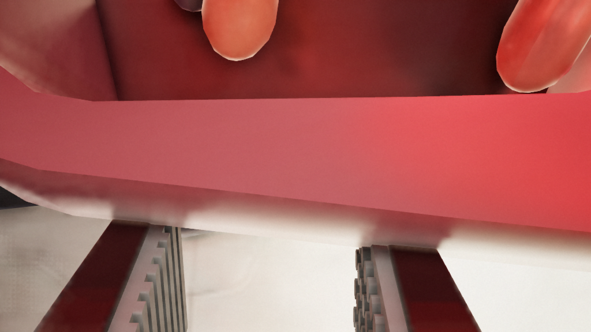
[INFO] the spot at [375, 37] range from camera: 14 centimeters
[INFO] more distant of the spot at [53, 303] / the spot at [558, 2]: The spot at [558, 2]
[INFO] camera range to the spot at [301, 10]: 14 centimeters
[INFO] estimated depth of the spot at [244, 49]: 11 centimeters
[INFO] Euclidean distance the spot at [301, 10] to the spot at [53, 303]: 8 centimeters
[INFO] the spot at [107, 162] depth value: 8 centimeters
